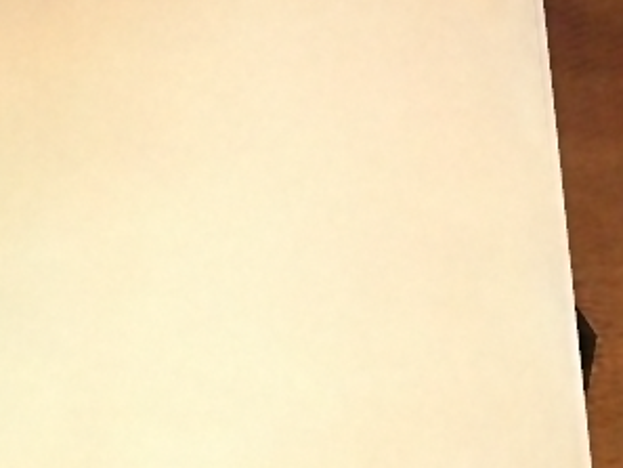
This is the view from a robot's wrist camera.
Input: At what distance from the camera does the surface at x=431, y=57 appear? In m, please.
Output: around 0.206 m
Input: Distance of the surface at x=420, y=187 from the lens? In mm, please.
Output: around 200 mm
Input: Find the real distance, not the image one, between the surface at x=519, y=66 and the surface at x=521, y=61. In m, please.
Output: around 0.001 m
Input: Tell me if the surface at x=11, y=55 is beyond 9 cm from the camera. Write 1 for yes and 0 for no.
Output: 1
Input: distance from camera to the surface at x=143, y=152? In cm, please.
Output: around 19.6 cm
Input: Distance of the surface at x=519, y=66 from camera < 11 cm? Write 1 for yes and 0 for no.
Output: 0
